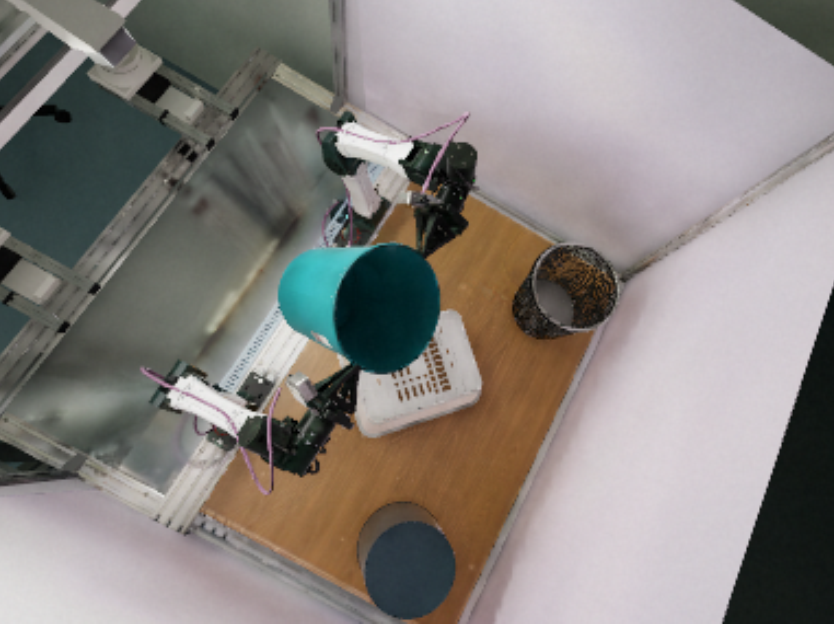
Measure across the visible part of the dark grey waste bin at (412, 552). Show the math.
True size ≈ 18.8 cm
Edges: (363, 574), (450, 545)
Apparent size = sqrt((450 - 363)^2 + (574 - 545)^2) = 92 px
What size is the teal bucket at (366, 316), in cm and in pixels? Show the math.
True size ≈ 32.0 cm
Edges: (280, 308), (439, 308)
Apparent size = 439 - 280 = 159 px
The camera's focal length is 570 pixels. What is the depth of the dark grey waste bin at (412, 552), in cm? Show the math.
Distance from the camera = focal length * true size / apparent size = 570 * 18.8 / 92 = 116.5 cm
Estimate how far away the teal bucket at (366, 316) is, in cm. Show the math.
Distance from the camera = focal length * true size / apparent size = 570 * 32.0 / 159 = 114.7 cm
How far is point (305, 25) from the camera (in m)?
1.747
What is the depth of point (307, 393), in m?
0.935
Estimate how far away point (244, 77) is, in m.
1.681
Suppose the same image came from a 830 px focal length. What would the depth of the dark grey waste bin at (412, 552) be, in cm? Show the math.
Distance from the camera = focal length * true size / apparent size = 830 * 18.8 / 92 = 169.6 cm
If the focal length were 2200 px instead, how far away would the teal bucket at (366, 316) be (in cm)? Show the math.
Distance from the camera = focal length * true size / apparent size = 2200 * 32.0 / 159 = 442.8 cm
